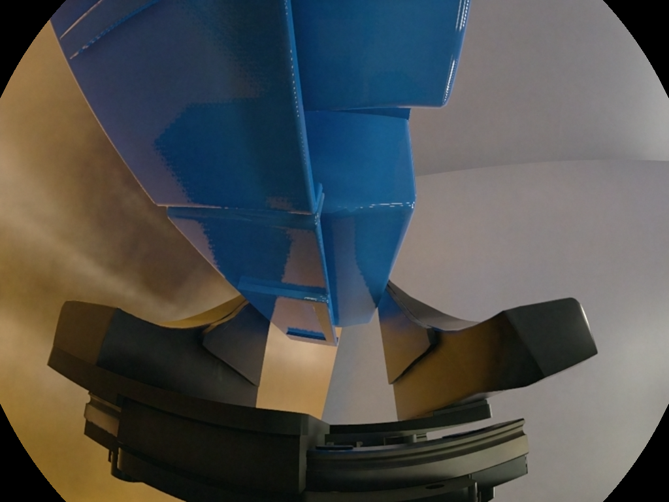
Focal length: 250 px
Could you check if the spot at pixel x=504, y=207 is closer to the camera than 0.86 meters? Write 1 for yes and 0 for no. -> 1
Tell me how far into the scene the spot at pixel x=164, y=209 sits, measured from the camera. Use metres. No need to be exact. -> It's 0.16 meters away.
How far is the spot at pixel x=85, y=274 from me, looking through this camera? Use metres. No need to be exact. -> Somewhere near 0.11 meters.
